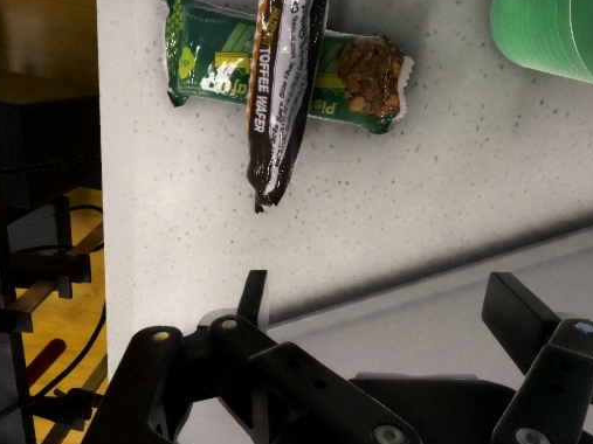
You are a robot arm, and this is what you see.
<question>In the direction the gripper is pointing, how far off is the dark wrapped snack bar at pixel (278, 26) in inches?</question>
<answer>1.8 in.</answer>
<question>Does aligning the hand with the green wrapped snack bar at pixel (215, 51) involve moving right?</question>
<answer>No.</answer>
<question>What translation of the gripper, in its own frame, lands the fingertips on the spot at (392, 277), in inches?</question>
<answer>Right: 1.3 in, down: 1.8 in, forward: 3.9 in.</answer>
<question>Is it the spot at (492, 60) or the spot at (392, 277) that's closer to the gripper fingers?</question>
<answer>The spot at (392, 277).</answer>
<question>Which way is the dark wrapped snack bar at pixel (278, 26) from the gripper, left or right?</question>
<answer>Left.</answer>
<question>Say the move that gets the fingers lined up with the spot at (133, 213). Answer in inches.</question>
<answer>Left: 5.5 in, up: 0.0 in.</answer>
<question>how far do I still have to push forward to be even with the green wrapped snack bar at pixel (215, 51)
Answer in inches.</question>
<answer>2.6 in.</answer>
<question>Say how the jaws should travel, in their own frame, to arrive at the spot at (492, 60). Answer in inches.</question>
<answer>Right: 2.9 in, up: 3.5 in, forward: 3.7 in.</answer>
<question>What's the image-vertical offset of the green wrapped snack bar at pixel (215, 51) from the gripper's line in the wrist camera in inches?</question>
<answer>Up: 3.6 in.</answer>
